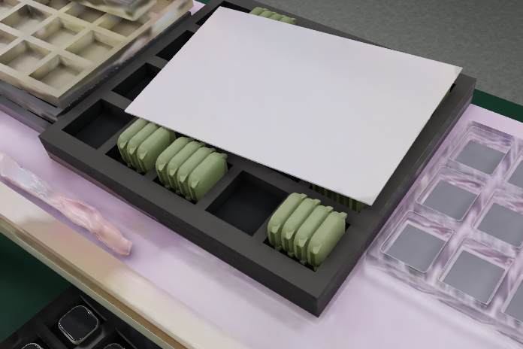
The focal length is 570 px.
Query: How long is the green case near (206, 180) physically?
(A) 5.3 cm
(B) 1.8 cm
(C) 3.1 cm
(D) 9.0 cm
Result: (A)
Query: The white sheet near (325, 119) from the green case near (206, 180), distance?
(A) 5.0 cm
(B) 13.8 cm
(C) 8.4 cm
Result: (B)
